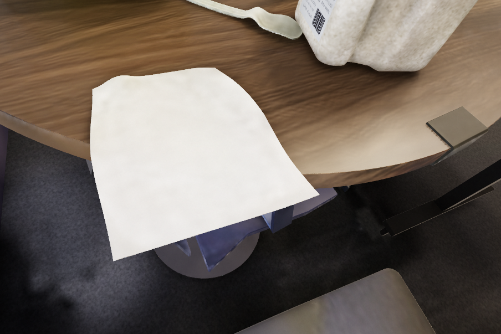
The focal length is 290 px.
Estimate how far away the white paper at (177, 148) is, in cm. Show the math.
Real size ≈ 11.4 cm
Opposite edges: (94, 175), (267, 121)
Apparent size = √((267 - 94)² + (175 - 121)²) = 181 px
Depth = focal length × real size / apparent size = 290 × 11.4 / 181 = 18.3 cm
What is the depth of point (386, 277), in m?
0.878
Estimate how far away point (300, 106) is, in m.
0.226
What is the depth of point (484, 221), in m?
1.517
